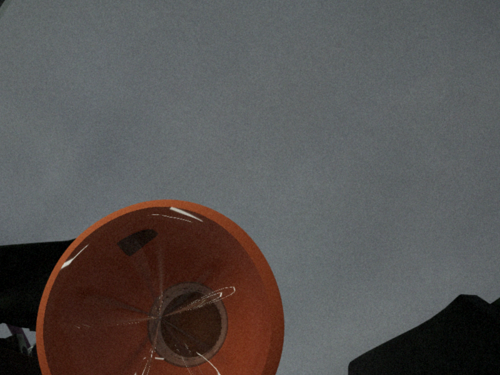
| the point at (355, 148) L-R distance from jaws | 17 centimeters right |
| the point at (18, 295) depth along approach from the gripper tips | 3 centimeters |
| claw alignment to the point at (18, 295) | 6 centimeters left, 0 centimeters up |
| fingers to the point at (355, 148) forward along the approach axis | 40 centimeters |
